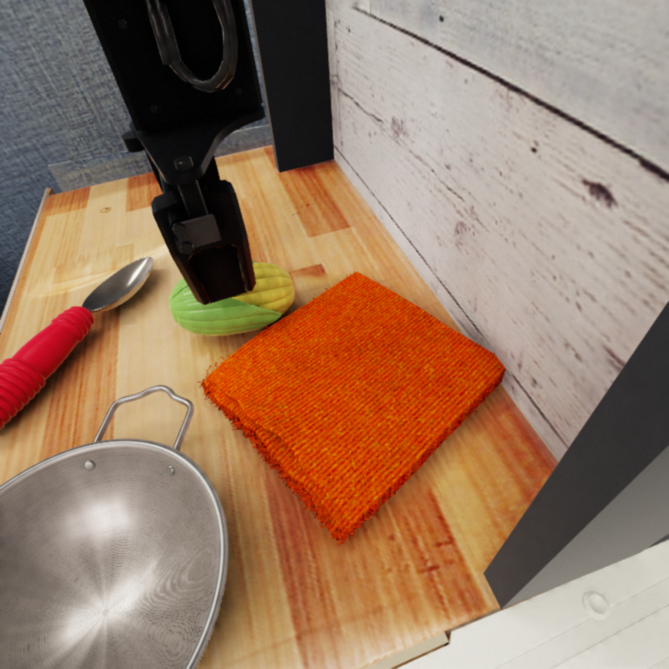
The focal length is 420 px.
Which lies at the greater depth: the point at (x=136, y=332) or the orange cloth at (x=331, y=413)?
the point at (x=136, y=332)

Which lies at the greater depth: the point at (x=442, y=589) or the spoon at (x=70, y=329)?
the spoon at (x=70, y=329)

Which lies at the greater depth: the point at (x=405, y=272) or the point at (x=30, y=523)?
the point at (x=405, y=272)

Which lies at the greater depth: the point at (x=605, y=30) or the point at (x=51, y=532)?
the point at (x=51, y=532)

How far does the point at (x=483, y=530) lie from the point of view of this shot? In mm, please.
approx. 159 mm

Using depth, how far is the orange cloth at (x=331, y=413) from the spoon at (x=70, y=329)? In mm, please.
approx. 150 mm

